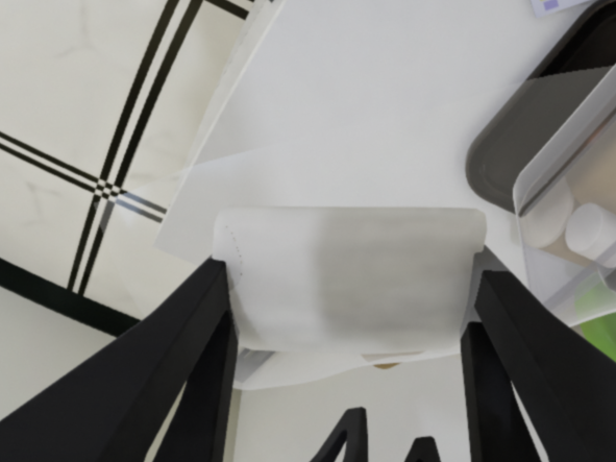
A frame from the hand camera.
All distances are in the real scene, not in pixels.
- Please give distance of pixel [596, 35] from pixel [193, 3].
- 31.6 inches
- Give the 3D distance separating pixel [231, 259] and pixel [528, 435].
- 2.7 inches
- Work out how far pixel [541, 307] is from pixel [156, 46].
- 38.2 inches
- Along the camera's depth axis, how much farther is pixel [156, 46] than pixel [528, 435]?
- 32.7 inches
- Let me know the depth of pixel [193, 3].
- 33.7 inches
